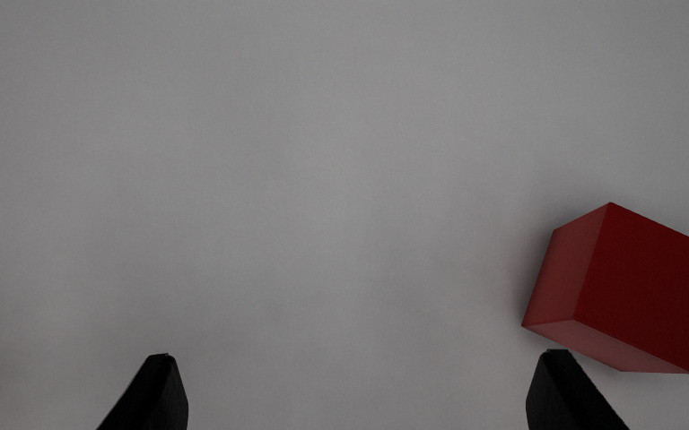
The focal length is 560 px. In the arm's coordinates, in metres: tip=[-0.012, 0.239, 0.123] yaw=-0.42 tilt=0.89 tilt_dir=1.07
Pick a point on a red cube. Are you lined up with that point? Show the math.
Red cube: pixel (616, 312)
Where the gripper would land if lowered vertically: (328, 367)
Error right in the picture ≈ 0.098 m
Error up in the picture ≈ 0.019 m
Picture right, in the arm's axes = (cos(yaw), sin(yaw)) = (cos(-0.42), sin(-0.42)) = (0.913, -0.408)
Picture up, in the arm's axes = (-sin(yaw), cos(yaw)) = (0.408, 0.913)
Move = error right × picture right + error up × picture up = 0.098 × (0.913, -0.408) + 0.019 × (0.408, 0.913) = (0.097, -0.023) m
New position = tip + move = (-0.012, 0.239) + (0.097, -0.023) = (0.085, 0.216) m
Length of the move = √(0.097² + (-0.023)²) = 0.100 m
Lined up (within 0.02 m)? 0.100 ≥ 0.02, so no
